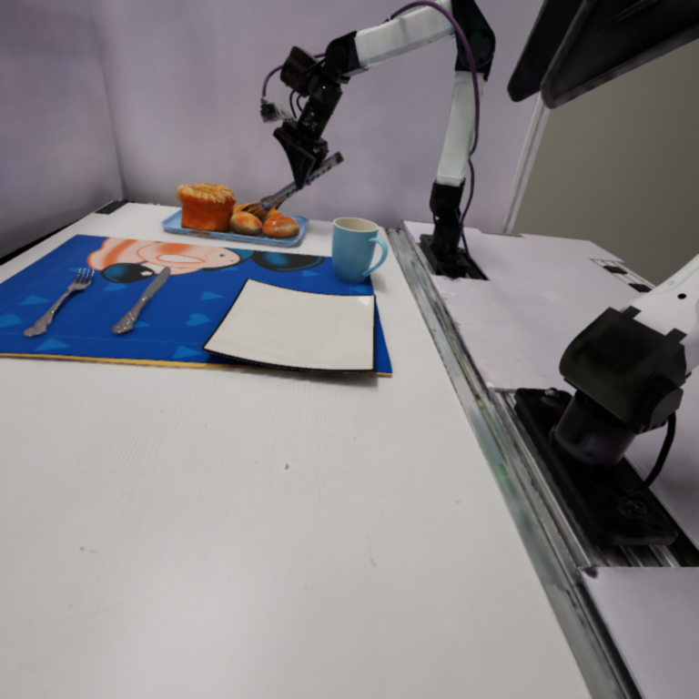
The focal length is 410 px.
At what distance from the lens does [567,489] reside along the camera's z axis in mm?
403

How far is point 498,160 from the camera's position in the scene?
1.134 m

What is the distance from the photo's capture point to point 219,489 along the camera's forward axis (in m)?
0.369

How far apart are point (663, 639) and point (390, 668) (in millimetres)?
204

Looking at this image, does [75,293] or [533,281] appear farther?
[533,281]

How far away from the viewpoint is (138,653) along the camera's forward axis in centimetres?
26.1

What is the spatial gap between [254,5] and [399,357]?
0.904 metres

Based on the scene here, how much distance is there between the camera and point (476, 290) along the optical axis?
817 mm

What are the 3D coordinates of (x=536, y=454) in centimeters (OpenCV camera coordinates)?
(20.6, 11.6, 45.5)

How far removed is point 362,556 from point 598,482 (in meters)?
0.237

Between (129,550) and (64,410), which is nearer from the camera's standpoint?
(129,550)

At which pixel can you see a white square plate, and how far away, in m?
[294, 344], 0.568 m

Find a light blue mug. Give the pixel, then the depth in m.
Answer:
(351, 247), 0.731 m

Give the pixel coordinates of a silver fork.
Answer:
(45, 321)

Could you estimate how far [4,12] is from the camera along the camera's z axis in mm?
664

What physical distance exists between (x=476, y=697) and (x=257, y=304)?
0.524m

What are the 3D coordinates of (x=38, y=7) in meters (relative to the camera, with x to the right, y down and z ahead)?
(-0.558, -0.613, 0.741)

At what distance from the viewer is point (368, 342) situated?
57.5 cm

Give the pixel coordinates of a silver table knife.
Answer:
[158,280]

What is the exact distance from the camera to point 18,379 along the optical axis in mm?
458

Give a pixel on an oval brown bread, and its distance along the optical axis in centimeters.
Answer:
(284, 228), 92.5 centimeters

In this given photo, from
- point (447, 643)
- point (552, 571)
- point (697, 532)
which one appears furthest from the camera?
point (697, 532)
